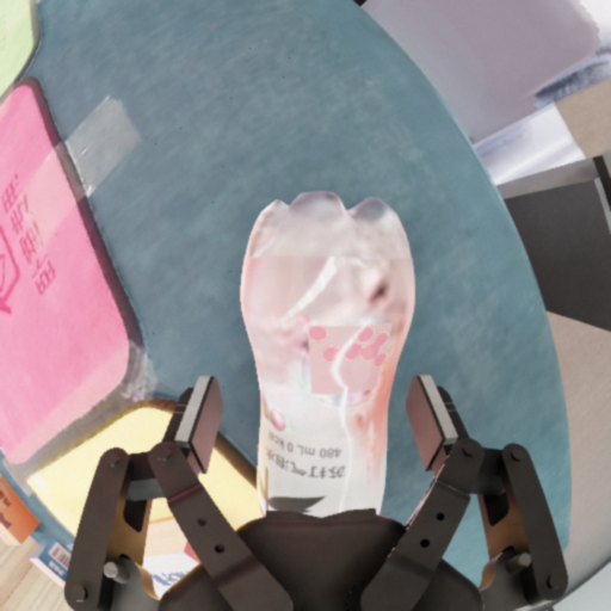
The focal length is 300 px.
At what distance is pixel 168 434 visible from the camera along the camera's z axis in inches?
3.75

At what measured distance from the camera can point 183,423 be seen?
0.096 m

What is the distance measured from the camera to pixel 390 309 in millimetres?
91

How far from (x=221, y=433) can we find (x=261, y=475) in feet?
0.179

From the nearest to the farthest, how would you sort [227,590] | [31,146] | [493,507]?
[227,590] → [493,507] → [31,146]

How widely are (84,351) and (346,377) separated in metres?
0.168

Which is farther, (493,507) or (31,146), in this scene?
(31,146)

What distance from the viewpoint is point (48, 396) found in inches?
6.48

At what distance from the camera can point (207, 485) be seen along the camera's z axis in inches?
6.78

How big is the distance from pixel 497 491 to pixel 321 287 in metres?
0.098

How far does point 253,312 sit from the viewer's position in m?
0.099

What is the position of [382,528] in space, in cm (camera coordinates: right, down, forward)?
(2.1, 6.0, 6.4)

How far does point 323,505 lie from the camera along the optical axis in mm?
104

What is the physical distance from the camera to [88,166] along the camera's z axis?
14.0 centimetres

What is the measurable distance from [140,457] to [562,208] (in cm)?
32.9

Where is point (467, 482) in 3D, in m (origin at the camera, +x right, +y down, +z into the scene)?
(0.050, 0.054, 0.072)

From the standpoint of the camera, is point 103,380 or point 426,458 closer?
point 426,458
